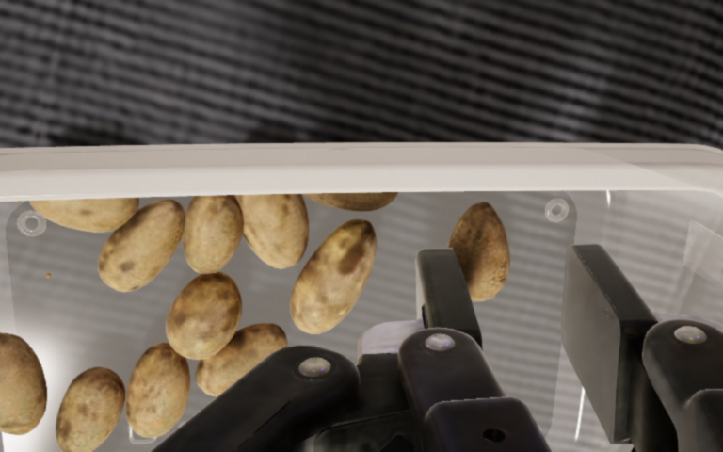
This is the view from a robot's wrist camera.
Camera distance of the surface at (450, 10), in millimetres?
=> I'd say 166 millimetres.
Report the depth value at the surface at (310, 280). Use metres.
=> Roughly 0.169 metres from the viewpoint.
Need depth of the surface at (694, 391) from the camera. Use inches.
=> Roughly 4.3 inches from the viewpoint.
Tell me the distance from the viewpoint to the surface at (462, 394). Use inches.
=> It's 4.4 inches away.
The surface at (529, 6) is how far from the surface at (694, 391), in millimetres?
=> approx 88 millimetres
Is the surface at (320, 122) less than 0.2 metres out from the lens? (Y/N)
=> Y
